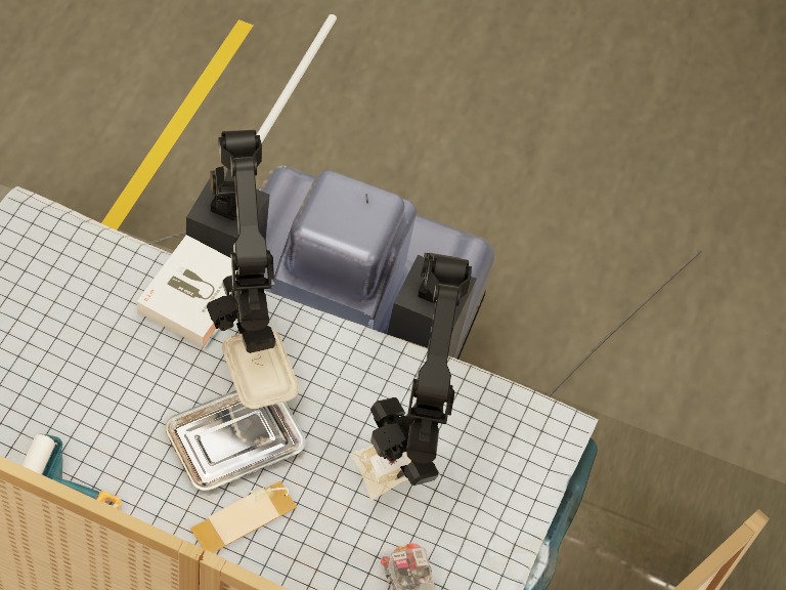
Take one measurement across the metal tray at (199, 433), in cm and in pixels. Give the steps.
Physical size: about 25.2 cm
Edge pixels: (179, 458), (290, 411)
Apparent size = sqrt((290 - 179)^2 + (458 - 411)^2) = 121 px
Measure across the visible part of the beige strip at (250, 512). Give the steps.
Physical size: about 20.9 cm
Edge pixels: (198, 541), (288, 492)
Apparent size = sqrt((288 - 198)^2 + (541 - 492)^2) = 102 px
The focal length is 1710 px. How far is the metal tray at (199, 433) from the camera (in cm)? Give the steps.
Distance = focal length * physical size / apparent size = 1710 * 25.2 / 121 = 356.1 cm
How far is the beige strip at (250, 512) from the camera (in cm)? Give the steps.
Distance = focal length * physical size / apparent size = 1710 * 20.9 / 102 = 350.4 cm
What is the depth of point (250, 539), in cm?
339.3
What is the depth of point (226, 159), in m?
3.401
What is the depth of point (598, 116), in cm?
495.1
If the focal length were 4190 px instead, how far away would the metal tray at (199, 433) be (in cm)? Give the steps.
Distance = focal length * physical size / apparent size = 4190 * 25.2 / 121 = 872.6 cm
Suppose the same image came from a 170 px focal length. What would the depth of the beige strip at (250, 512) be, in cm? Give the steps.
Distance = focal length * physical size / apparent size = 170 * 20.9 / 102 = 34.8 cm
